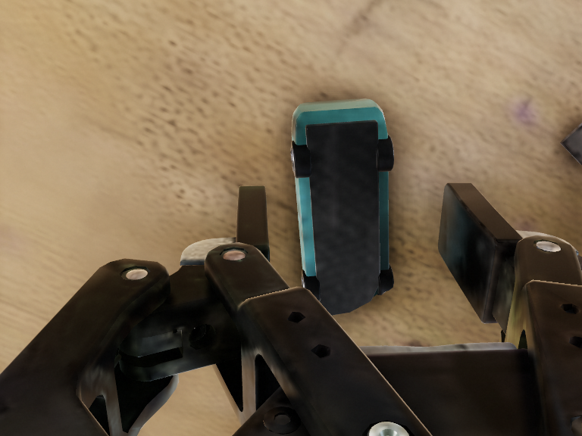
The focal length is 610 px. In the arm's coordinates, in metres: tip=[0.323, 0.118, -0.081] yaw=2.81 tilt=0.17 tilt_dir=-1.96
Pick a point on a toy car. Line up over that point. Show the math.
Toy car: at (328, 202)
Where the gripper would land: (348, 208)
Offset right in the image ~ -0.006 m
Offset up in the image ~ 0.001 m
Image right, in the arm's axes = (cos(yaw), sin(yaw)) = (cos(2.81), sin(2.81)) = (-0.946, 0.326)
Image up, in the arm's axes = (-sin(yaw), cos(yaw)) = (-0.326, -0.946)
Move = offset right * image right + offset up * image up = -0.006 * (-0.946, 0.326) + 0.001 * (-0.326, -0.946) = (0.005, -0.003) m
Goal = tip + move = (0.323, 0.118) + (0.005, -0.003) = (0.328, 0.115) m
Distance to move = sqrt(0.005**2 + (-0.003)**2) = 0.006 m
Lined up before the move (within 0.02 m)? 0.006 < 0.02, so yes
